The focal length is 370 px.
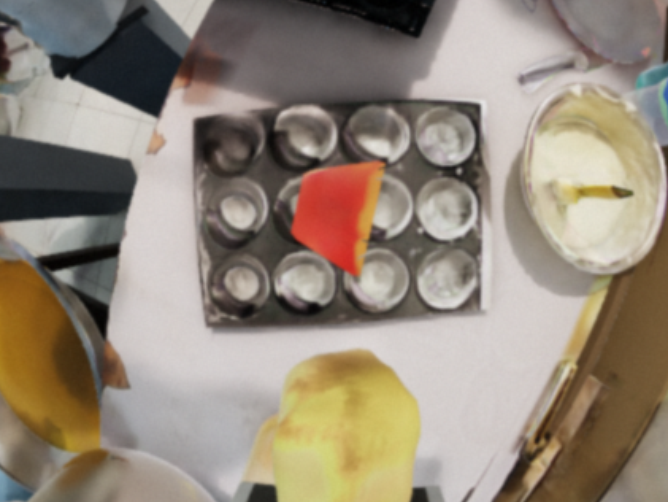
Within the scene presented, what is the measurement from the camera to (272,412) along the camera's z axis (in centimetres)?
45.4

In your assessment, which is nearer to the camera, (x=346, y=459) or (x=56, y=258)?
(x=346, y=459)

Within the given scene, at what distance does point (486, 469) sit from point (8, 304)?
99.0 centimetres

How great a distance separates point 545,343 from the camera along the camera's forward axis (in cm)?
43.2

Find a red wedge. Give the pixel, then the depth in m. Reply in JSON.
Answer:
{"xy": [330, 231], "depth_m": 0.405}

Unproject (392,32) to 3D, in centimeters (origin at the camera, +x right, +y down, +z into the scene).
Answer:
(6.7, -27.4, 40.1)

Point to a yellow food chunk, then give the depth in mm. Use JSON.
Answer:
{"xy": [345, 401], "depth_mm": 83}

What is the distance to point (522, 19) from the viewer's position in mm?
390

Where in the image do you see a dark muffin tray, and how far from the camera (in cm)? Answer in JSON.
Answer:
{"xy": [262, 270], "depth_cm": 41.4}

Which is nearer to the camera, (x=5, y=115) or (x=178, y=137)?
(x=178, y=137)

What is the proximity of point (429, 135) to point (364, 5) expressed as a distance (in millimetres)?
171

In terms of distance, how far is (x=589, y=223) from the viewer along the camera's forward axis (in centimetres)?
39.0

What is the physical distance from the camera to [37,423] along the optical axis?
0.616 m

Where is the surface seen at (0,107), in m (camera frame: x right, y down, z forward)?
(-1.355, -0.612, 0.987)

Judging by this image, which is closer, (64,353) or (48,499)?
(48,499)

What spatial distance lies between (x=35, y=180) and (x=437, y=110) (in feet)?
2.709

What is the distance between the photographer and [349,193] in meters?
0.400

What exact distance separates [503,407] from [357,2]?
548 millimetres

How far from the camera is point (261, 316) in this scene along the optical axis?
1.375 feet

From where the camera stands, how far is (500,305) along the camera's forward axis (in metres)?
0.429
